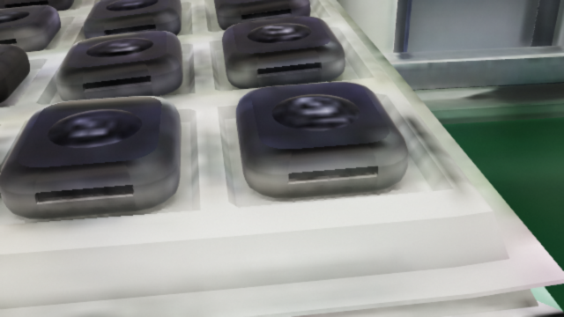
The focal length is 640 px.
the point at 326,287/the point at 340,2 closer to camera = the point at 326,287
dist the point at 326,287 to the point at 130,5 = 18 centimetres
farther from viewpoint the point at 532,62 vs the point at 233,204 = the point at 532,62
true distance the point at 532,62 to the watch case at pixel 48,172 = 44 centimetres
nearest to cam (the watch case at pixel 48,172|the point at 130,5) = the watch case at pixel 48,172
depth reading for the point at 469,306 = 15 centimetres
